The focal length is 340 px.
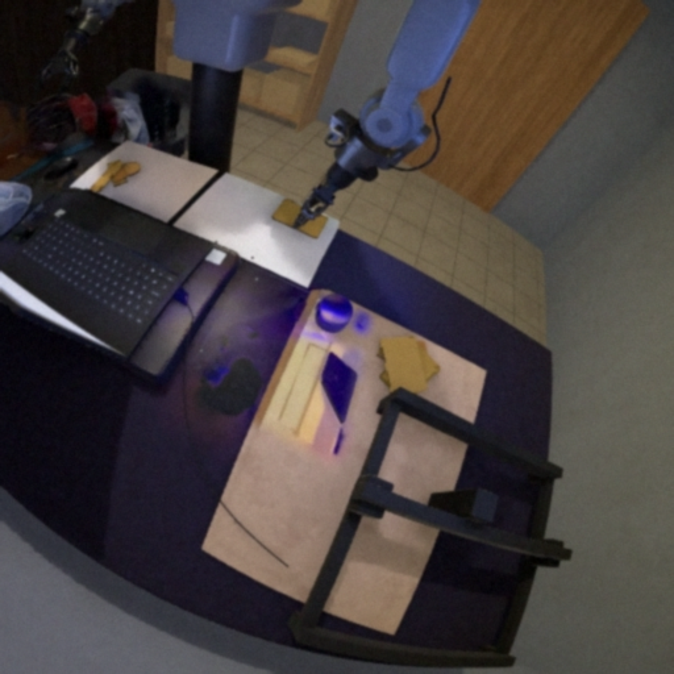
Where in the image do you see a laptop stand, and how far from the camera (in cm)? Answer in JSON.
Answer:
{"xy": [157, 357], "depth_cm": 45.8}

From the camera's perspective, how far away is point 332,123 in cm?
44.9

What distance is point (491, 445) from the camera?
504mm

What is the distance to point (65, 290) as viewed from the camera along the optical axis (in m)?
0.44

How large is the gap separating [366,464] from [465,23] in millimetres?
585

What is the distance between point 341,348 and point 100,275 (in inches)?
17.21

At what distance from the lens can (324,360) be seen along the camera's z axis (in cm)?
56.3

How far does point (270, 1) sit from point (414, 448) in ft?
2.82

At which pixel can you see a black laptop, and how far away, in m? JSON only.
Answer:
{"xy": [75, 262], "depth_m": 0.464}

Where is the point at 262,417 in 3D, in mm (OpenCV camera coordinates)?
(-112, 122, 495)

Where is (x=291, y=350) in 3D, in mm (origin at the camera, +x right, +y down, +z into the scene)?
(-75, 23, 557)

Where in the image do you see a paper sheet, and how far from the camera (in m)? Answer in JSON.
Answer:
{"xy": [163, 196], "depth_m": 0.627}

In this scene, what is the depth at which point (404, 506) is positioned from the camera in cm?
37.6

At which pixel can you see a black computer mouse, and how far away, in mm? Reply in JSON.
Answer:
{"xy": [66, 163], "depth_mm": 564}

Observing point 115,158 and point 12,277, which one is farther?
point 115,158

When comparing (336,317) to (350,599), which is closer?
(350,599)

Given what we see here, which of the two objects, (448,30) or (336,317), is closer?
(448,30)

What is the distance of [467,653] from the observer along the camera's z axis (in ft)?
1.14

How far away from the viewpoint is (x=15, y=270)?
1.348 ft

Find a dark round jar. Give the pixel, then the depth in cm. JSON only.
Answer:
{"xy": [336, 310], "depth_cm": 57.0}

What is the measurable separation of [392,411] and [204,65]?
0.82 meters

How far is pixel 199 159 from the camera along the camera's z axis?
800 millimetres
